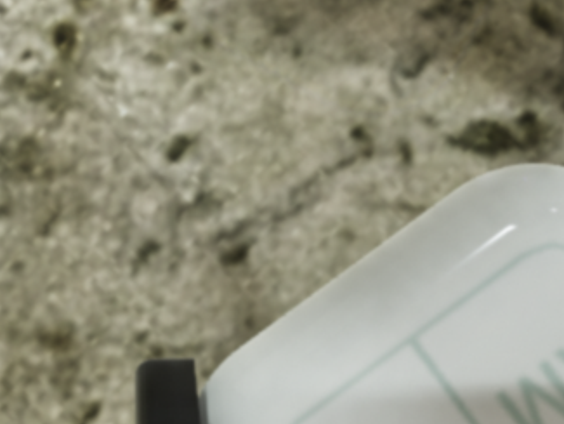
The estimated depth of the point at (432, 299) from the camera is 15.2 centimetres.
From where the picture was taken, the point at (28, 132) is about 21.9 centimetres away.
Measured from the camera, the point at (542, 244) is 15.3 centimetres away.
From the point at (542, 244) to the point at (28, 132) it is 9.6 centimetres.
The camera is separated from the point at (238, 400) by 15.2 centimetres.
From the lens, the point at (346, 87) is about 22.2 centimetres away.
